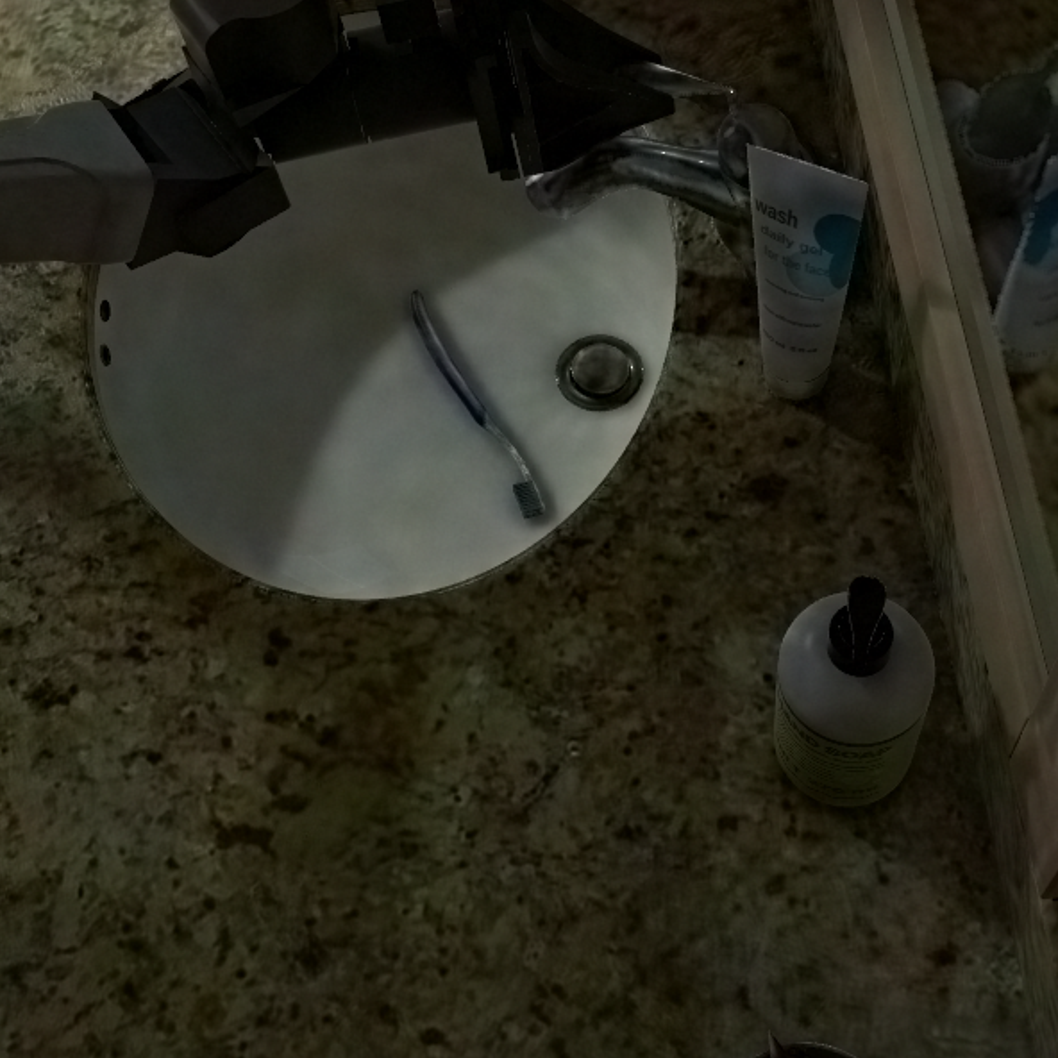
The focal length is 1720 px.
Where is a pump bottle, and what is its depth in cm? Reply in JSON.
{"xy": [871, 647], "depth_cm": 71.4}
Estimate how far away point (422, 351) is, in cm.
114.1
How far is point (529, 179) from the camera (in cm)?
95.3
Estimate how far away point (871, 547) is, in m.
0.899
